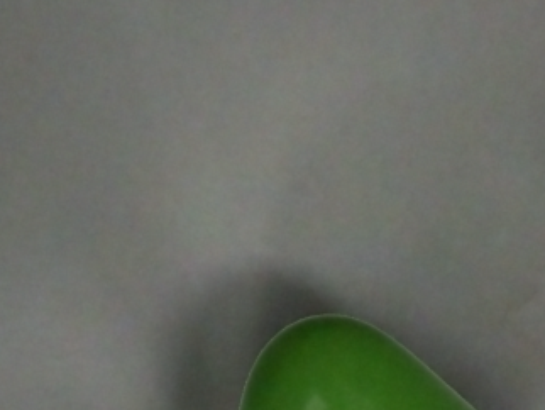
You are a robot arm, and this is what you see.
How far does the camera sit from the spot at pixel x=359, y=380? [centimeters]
around 7.8 centimeters
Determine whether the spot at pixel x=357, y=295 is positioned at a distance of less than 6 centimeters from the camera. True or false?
false
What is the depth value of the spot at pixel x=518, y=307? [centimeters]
around 11.5 centimeters
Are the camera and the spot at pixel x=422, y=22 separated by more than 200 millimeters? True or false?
false
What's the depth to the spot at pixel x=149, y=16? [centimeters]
around 8.8 centimeters
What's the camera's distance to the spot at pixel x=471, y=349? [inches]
around 4.7 inches
